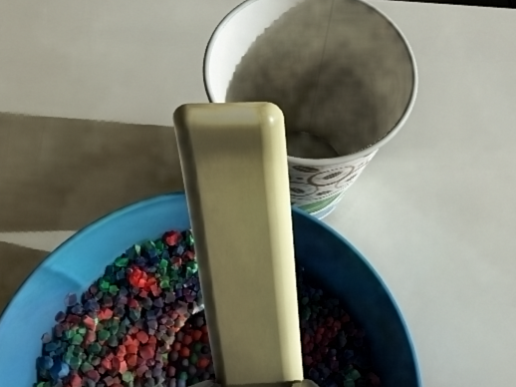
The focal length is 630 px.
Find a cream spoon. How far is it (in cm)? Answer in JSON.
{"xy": [256, 260], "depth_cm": 7.3}
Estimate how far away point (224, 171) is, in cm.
6.6
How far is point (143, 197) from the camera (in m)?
0.352
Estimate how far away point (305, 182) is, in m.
0.272
